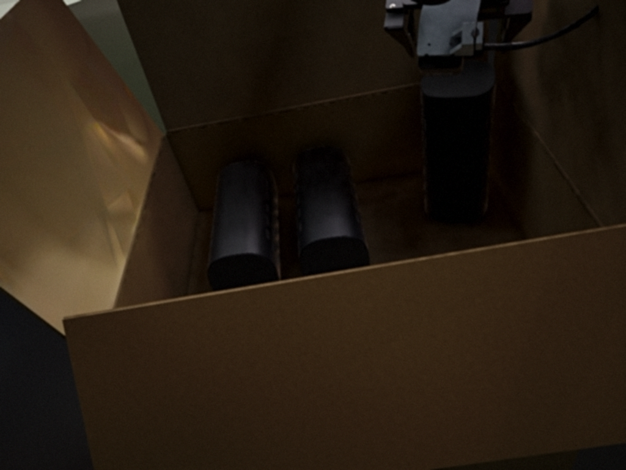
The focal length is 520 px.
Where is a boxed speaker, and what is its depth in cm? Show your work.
Position in the image: (445, 177)
Endpoints: (422, 141), (491, 141)
Size in the image = 491 - 422 = 69 px
Physical size: about 8.6 cm
Distance from the camera = focal length * physical size / size in the image = 520 * 8.6 / 69 = 64.8 cm
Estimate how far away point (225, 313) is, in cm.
41.7
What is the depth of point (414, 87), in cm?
75.1
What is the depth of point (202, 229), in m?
0.84
